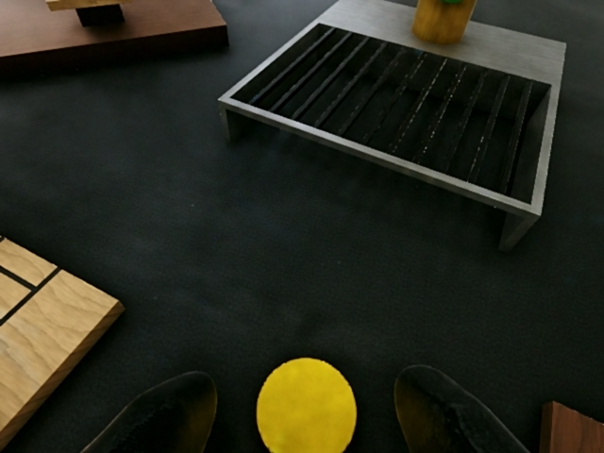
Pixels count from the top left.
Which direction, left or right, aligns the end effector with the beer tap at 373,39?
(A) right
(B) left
(A) right
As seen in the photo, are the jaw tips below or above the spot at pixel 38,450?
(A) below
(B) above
(B) above
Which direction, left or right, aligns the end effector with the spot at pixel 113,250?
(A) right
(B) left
(B) left
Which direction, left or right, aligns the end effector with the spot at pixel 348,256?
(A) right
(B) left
(A) right
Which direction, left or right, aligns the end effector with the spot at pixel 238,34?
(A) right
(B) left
(B) left
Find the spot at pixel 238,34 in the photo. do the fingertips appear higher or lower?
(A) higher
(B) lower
(B) lower
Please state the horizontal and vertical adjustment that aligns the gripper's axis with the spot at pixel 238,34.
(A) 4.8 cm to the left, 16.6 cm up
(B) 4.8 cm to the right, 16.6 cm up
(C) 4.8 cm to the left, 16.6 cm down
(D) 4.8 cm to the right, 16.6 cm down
(A) 4.8 cm to the left, 16.6 cm up
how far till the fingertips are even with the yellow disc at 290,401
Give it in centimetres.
0.7 cm.
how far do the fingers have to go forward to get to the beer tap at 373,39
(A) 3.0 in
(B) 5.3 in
(B) 5.3 in
